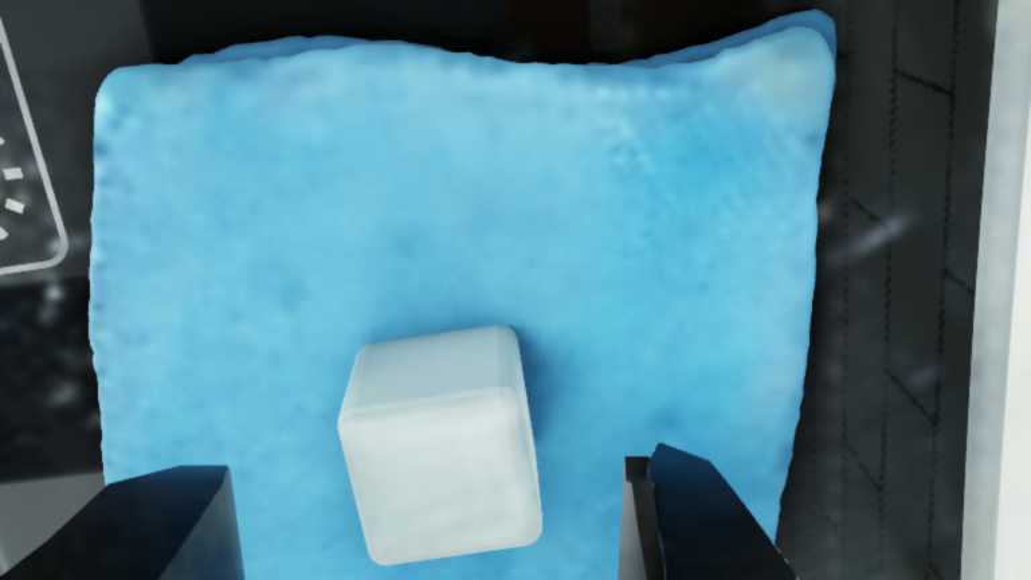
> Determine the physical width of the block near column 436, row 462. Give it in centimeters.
roughly 2.5 centimeters
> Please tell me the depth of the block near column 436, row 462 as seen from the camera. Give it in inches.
roughly 4.9 inches
